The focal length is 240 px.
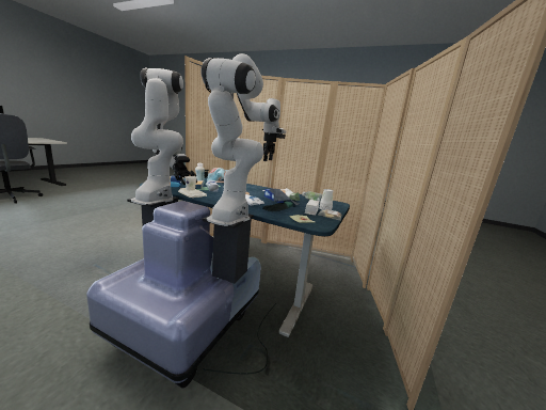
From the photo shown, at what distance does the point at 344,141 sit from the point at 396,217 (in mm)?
971

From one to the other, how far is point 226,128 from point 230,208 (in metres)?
0.358

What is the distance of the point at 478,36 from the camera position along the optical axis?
1.039 m

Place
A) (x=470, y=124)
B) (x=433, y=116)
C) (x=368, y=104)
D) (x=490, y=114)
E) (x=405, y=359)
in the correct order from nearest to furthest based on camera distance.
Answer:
(x=490, y=114), (x=470, y=124), (x=405, y=359), (x=433, y=116), (x=368, y=104)

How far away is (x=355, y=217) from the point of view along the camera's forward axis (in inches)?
96.09

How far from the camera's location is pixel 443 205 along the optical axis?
1112mm

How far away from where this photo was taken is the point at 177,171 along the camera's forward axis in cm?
154.9

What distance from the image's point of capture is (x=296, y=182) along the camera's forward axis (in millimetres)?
2489

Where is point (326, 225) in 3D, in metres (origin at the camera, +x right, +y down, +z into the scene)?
(0.281, 0.108, 1.240)

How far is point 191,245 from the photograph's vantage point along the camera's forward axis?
1.135 m

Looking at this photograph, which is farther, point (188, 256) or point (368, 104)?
point (368, 104)

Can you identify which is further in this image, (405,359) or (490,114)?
(405,359)

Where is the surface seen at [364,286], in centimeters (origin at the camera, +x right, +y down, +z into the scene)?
(78.7, 70.4, 205.2)

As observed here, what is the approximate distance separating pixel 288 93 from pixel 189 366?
223.6 centimetres

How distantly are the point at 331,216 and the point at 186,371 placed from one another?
3.328ft

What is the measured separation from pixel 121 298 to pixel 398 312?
59.13 inches

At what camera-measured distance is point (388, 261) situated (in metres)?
1.684

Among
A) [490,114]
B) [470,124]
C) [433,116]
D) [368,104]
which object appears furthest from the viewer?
[368,104]

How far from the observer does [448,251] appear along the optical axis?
101.3cm

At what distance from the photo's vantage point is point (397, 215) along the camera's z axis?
163.9 cm

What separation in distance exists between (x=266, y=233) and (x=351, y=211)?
949mm

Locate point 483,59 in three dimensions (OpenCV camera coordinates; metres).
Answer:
(0.865, -0.598, 0.976)
